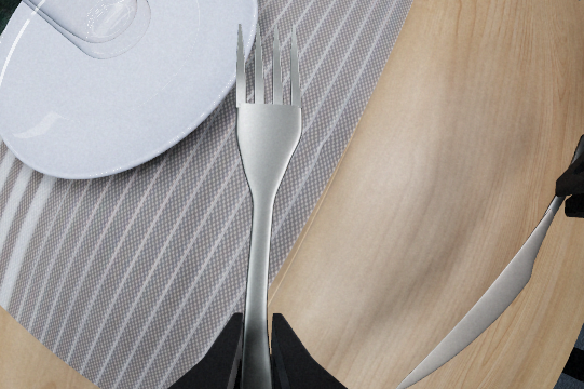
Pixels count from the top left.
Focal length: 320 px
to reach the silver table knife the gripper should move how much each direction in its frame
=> 5.4in to the right; 0.1in up; 0.9in forward.
